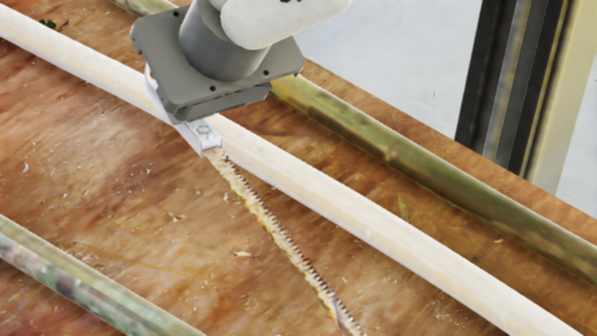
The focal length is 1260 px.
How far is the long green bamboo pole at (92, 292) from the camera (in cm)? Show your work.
Actual size ≈ 2.6 cm
Opposite edges: (83, 308), (103, 274)
Apparent size = √((103 - 83)² + (308 - 274)²) = 39 px
Distance from the camera = focal length · actual size / apparent size = 1260 · 2.6 / 39 = 84.0 cm
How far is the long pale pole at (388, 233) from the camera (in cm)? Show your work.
Actual size ≈ 2.8 cm
Opposite edges: (378, 250), (399, 217)
Apparent size = √((399 - 378)² + (250 - 217)²) = 39 px
Distance from the camera = focal length · actual size / apparent size = 1260 · 2.8 / 39 = 90.5 cm
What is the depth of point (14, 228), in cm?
88.8
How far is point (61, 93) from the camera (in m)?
1.050
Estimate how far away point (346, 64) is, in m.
2.264
